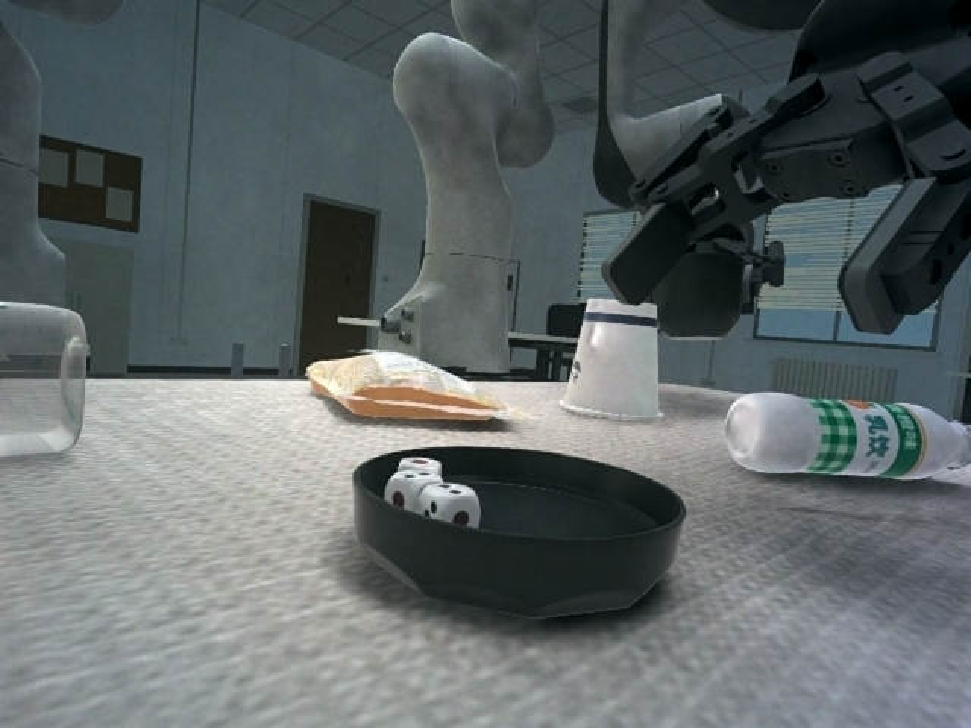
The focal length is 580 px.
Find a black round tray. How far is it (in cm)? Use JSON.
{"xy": [613, 549], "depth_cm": 11.3}
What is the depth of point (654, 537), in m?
0.119
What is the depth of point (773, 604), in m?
0.133
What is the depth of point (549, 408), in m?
0.456
